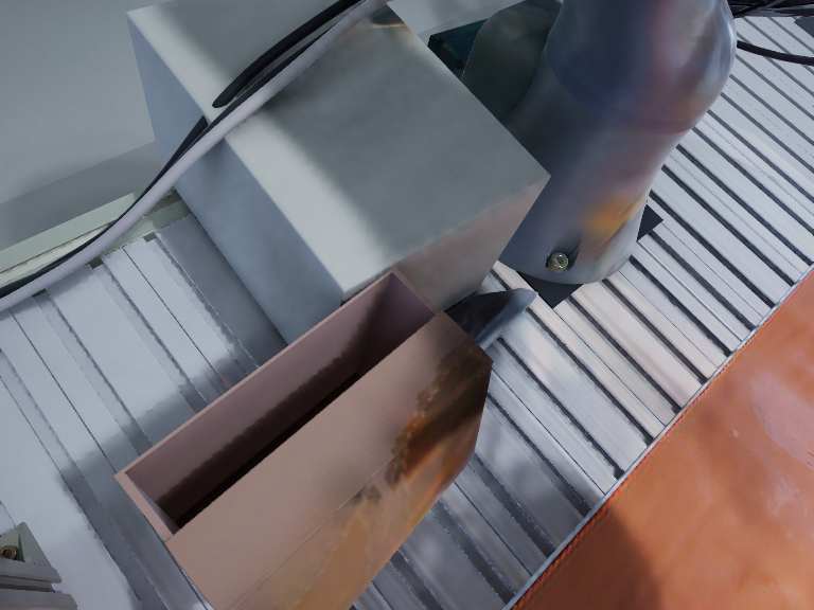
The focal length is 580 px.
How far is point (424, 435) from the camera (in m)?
0.283
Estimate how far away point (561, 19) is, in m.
0.417
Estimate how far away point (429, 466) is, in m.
0.282
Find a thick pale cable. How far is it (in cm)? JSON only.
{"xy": [215, 132], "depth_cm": 33.6}
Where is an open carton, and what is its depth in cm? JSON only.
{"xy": [354, 456], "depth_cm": 26.9}
